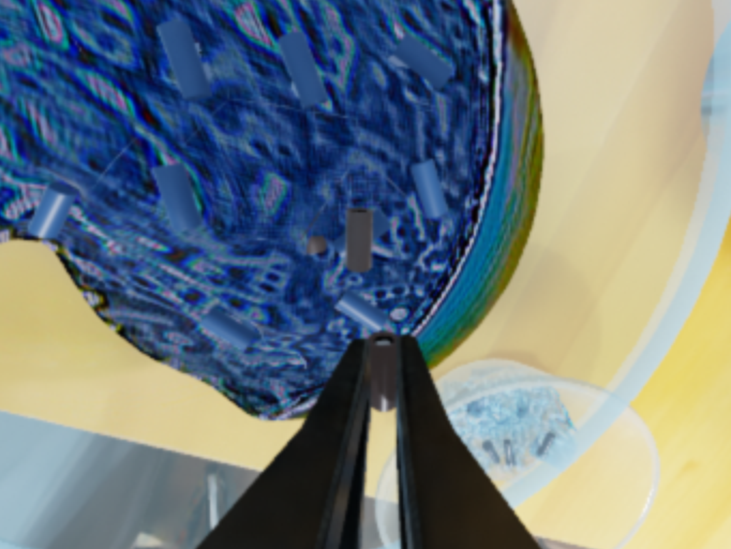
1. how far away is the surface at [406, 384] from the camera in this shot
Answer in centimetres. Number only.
7.3
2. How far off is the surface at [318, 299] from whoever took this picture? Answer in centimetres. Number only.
13.2
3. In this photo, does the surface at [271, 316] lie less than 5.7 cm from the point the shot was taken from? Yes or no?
no
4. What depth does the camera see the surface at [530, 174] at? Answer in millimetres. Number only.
131
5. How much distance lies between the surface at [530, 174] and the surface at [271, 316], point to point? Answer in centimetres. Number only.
11.5
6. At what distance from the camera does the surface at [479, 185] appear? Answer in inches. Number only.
5.1
